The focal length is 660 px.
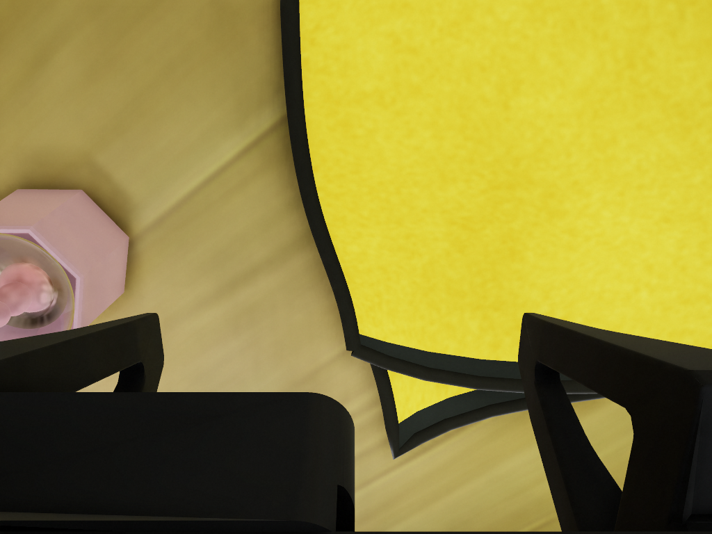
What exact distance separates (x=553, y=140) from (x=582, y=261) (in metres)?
0.042

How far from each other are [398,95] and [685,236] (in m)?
0.101

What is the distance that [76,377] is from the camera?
4.64 inches

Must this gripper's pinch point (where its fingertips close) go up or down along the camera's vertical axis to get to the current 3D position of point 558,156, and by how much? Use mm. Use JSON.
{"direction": "up", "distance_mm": 50}

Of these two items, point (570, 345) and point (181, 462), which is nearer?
point (181, 462)

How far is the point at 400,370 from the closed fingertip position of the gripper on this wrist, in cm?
6.8

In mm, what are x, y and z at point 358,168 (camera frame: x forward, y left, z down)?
(200, -1, -30)

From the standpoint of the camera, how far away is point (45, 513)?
68mm

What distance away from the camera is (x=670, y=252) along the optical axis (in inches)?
8.24

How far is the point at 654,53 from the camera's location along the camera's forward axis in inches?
7.24

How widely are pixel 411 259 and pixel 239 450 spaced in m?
0.144

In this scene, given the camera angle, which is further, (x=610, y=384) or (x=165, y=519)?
(x=610, y=384)

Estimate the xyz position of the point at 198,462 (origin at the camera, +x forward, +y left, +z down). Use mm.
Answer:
(72, 17, 22)

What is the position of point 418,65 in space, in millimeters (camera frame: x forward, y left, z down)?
(187, -18, -57)

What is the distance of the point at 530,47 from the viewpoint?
0.185 meters

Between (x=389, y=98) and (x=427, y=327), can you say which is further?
(x=427, y=327)

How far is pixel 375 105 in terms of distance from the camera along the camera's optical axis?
192mm

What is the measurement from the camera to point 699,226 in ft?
0.674

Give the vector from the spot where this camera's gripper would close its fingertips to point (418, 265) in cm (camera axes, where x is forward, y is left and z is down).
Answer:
(4.8, -2.4, -1.8)

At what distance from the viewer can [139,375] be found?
151mm

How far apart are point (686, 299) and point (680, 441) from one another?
0.142 metres

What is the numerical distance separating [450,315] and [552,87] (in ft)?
0.257

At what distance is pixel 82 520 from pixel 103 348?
0.230ft

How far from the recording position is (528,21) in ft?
0.597

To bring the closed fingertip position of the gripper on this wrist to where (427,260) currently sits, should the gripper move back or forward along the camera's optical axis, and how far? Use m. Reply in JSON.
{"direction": "forward", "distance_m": 0.047}

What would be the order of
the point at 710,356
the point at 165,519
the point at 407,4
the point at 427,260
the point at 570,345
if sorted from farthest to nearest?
1. the point at 427,260
2. the point at 407,4
3. the point at 570,345
4. the point at 710,356
5. the point at 165,519

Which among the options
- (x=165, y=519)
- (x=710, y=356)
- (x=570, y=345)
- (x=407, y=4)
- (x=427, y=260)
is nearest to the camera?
(x=165, y=519)
